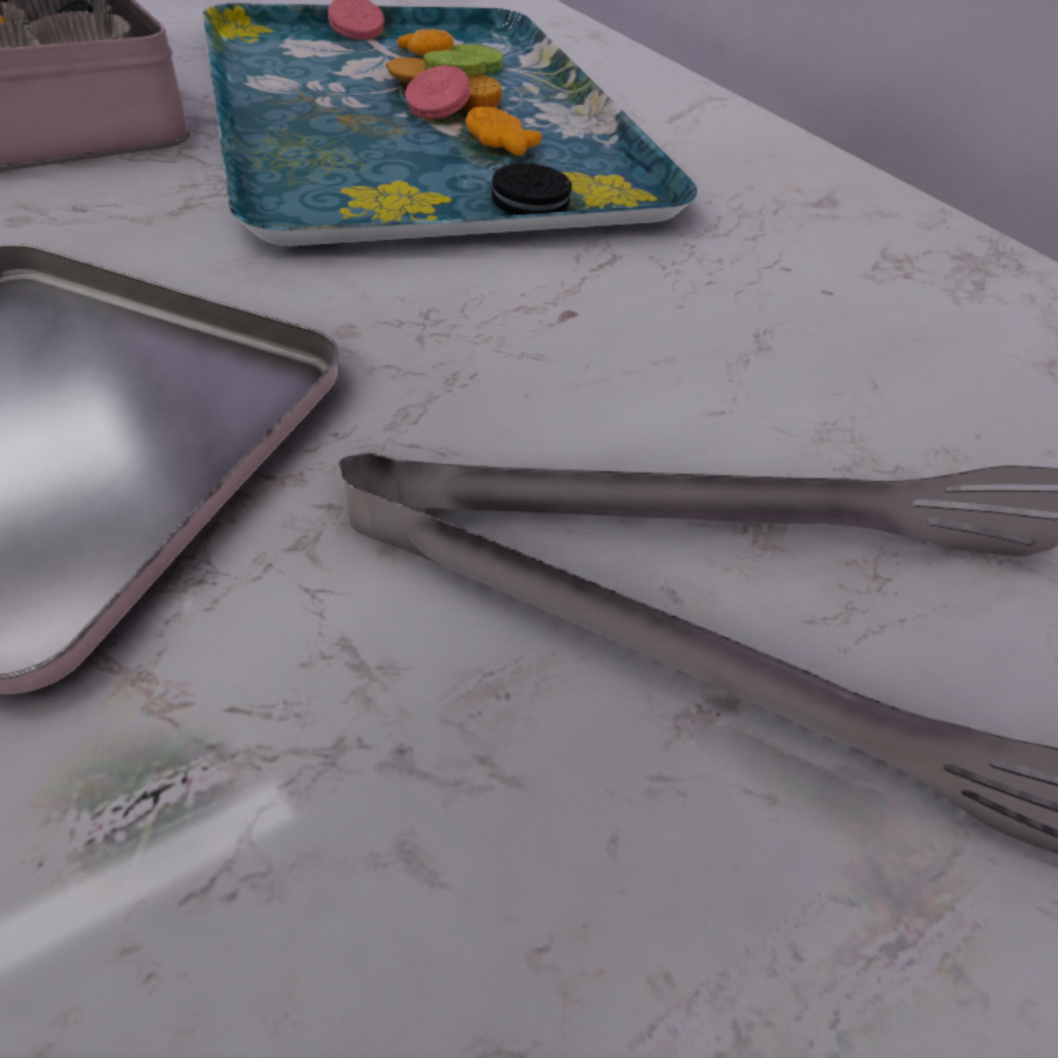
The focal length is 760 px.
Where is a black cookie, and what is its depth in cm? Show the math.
Position in the image: (509, 186)
Opposite edges: (492, 188), (571, 188)
Span in pixels = 571 − 492 = 79 px
Actual span ≈ 4.6 cm
Depth = focal length × actual span ÷ span in pixels = 760 × 4.6 ÷ 79 = 44.3 cm
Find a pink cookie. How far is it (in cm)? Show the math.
Position in the image: (433, 87)
Opposite edges: (407, 102), (468, 82)
Span in pixels = √((468 − 407)² + (102 − 82)²) = 64 px
Actual span ≈ 4.3 cm
Depth = focal length × actual span ÷ span in pixels = 760 × 4.3 ÷ 64 = 51.1 cm
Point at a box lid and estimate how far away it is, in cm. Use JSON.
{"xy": [14, 378], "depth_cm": 30.9}
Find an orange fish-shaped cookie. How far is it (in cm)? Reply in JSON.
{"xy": [484, 123], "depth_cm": 49.0}
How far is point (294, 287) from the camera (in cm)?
37.3
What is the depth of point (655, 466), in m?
0.308
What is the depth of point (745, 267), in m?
0.427
